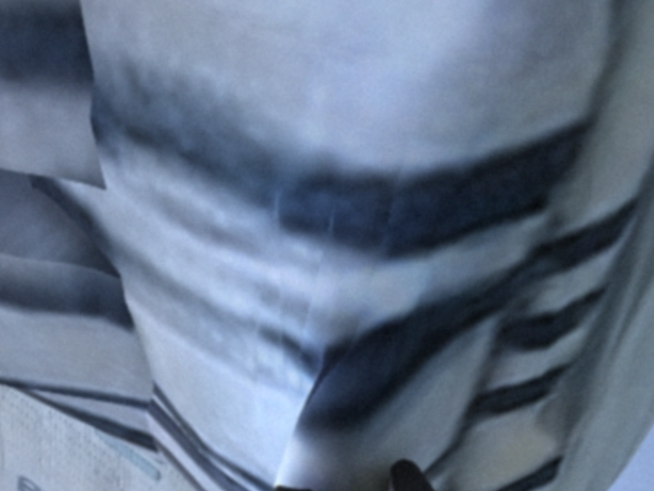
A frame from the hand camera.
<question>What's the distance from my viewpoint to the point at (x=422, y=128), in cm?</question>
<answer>8.9 cm</answer>
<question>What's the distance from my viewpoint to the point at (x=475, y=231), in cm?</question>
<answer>9.8 cm</answer>
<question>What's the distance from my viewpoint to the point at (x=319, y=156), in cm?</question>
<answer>9.4 cm</answer>
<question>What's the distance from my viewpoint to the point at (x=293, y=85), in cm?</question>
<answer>9.2 cm</answer>
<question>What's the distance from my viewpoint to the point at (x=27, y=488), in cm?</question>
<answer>64.4 cm</answer>
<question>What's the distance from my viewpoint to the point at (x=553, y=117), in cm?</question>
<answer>9.2 cm</answer>
